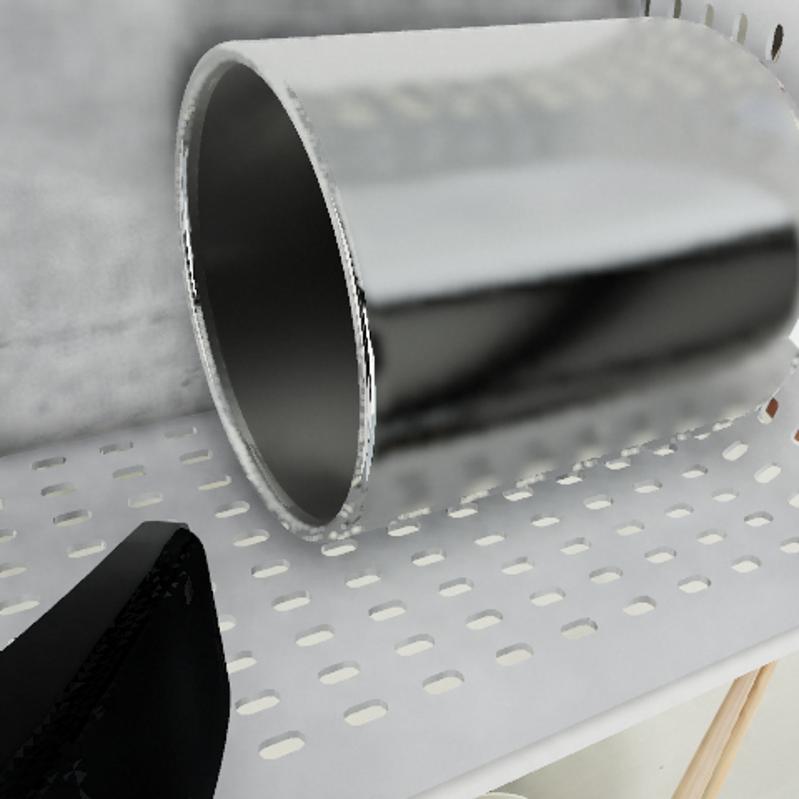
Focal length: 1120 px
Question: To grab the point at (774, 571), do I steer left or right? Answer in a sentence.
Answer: To center on the point at (774, 571), the arm must translate right.

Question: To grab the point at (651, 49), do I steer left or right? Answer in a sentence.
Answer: To center on the point at (651, 49), the arm must translate right.

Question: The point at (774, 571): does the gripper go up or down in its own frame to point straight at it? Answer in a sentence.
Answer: In gripper coordinates, pointing straight at the point at (774, 571) requires the gripper to move down.

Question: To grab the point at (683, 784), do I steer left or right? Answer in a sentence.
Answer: To center on the point at (683, 784), the arm must translate right.

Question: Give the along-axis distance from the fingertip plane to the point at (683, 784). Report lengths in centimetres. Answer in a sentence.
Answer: Only counting the approach direction, the point at (683, 784) is forward of the fingertip plane by 8.6 centimetres.

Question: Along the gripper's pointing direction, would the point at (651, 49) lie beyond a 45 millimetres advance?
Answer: Yes.

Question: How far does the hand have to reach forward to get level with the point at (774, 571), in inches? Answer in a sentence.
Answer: Projected onto the approach axis, the distance from the fingertips to the point at (774, 571) comes to 2.5 inches.

